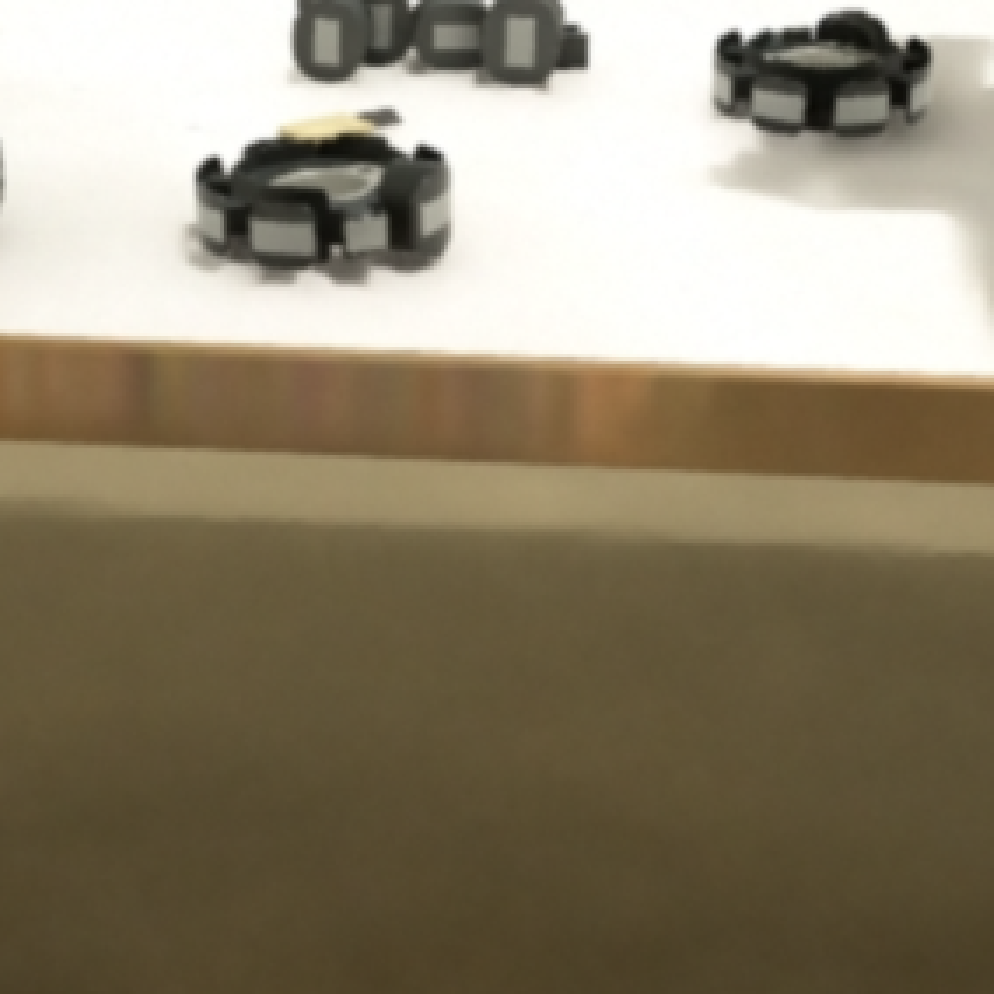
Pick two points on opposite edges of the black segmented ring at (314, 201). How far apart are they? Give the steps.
Actual span ≈ 8.2 cm
Edges: (196, 208), (451, 194)
Span in pixels = √((451 − 196)² + (208 − 194)²) = 255 px
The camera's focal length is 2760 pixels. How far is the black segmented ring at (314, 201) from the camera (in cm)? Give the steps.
Depth = focal length × actual span ÷ span in pixels = 2760 × 8.2 ÷ 255 = 88.8 cm
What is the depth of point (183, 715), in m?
2.30
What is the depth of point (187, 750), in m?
2.24
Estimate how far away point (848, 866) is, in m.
2.10
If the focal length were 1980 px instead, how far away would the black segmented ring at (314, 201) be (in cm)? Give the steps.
Depth = focal length × actual span ÷ span in pixels = 1980 × 8.2 ÷ 255 = 63.7 cm
